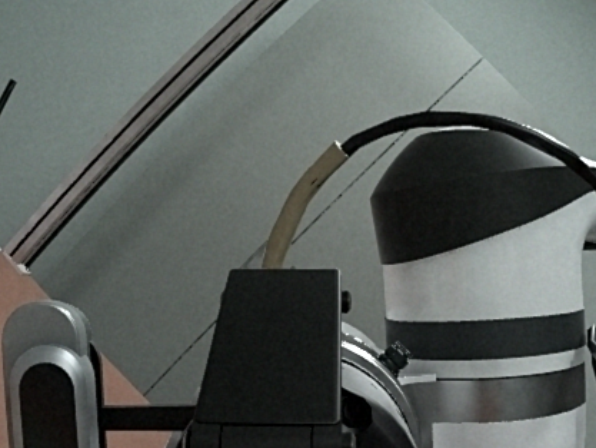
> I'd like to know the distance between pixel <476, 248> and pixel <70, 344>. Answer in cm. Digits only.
17
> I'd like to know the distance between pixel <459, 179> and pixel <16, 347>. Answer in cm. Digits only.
19
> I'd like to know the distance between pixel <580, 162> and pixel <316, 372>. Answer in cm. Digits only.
13
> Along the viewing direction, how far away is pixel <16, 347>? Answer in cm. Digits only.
22
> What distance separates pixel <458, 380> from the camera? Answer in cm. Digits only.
31
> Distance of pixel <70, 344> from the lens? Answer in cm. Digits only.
22
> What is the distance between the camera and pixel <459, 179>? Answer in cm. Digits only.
31
